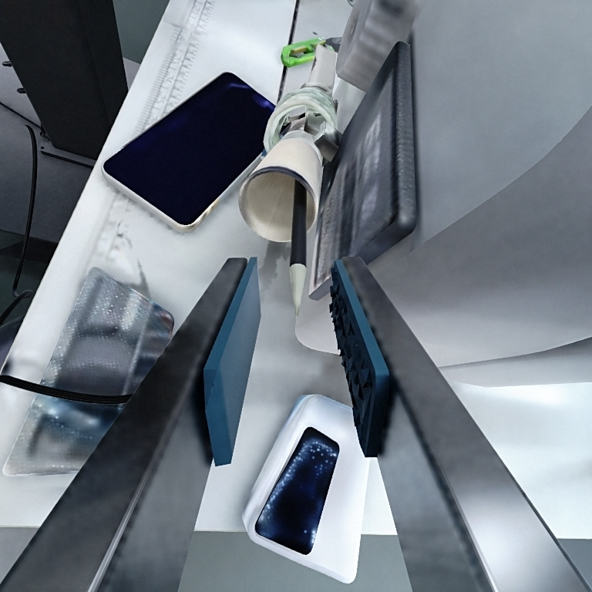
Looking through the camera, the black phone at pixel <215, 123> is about 257 mm away.
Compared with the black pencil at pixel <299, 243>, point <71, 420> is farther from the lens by 34 mm.
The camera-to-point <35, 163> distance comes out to 383 mm.
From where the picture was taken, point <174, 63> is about 276 mm away.
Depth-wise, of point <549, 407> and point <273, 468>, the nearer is point <273, 468>.
